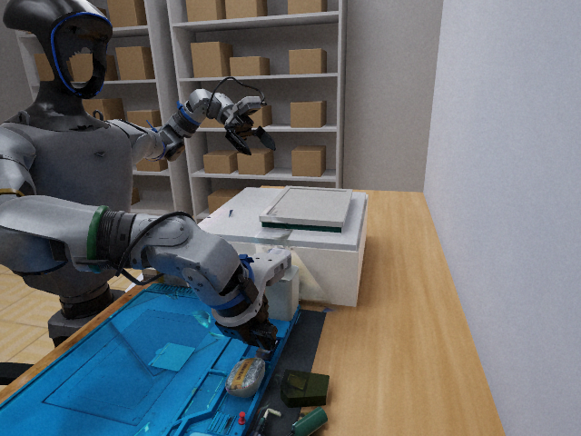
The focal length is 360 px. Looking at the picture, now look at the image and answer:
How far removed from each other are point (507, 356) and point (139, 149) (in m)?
0.699

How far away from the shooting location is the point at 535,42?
14.81 inches

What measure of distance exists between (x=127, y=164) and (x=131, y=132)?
0.255 ft

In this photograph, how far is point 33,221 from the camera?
0.340 meters

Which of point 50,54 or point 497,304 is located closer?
point 497,304

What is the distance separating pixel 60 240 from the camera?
0.337 m

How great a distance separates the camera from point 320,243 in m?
0.585

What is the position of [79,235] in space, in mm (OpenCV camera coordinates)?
(-201, 17, 342)

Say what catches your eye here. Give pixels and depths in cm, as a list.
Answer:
- green cylinder (318, 421): 39.6 cm
- dark green box (297, 388): 43.7 cm

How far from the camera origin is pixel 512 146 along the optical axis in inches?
16.65

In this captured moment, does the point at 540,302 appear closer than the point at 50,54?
Yes

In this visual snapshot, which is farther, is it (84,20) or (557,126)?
(84,20)

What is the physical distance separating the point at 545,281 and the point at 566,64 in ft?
0.616

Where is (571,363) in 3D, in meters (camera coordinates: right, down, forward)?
(0.213, 0.110, 0.272)

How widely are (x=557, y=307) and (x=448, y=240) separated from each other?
48.6 cm

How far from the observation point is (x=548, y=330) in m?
0.310

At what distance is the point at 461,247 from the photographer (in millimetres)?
643

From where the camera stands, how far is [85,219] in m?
0.352
